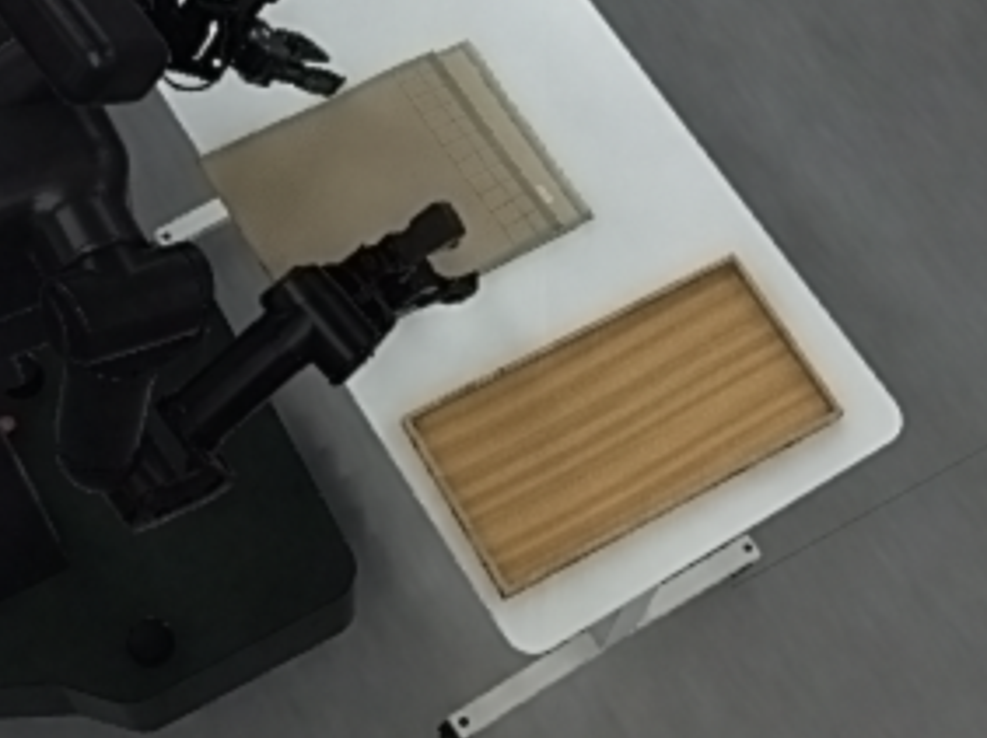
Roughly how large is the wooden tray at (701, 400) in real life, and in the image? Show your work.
True size ≈ 47.7 cm
Edges: (458, 506), (776, 335)
Size in the image = √((776 - 458)² + (506 - 335)²) = 361 px
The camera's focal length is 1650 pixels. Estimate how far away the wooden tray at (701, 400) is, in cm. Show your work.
Depth = focal length · true size / size in the image = 1650 · 47.7 / 361 = 218.0 cm
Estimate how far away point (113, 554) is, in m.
2.42
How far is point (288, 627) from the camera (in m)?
2.41
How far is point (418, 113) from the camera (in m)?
2.25
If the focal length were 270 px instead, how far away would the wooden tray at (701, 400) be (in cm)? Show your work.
Depth = focal length · true size / size in the image = 270 · 47.7 / 361 = 35.7 cm
